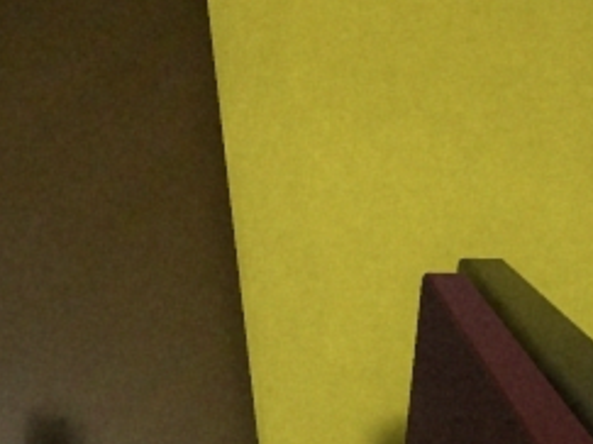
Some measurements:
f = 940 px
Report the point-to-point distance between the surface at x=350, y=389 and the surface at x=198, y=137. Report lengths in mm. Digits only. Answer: 45
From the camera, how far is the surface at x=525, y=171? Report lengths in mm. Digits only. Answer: 145
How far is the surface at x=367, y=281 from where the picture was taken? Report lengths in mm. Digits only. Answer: 132
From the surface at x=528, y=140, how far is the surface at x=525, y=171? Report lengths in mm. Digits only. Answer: 6
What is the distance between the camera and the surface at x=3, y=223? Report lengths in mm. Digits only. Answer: 131
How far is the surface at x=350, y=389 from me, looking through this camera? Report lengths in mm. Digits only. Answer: 124
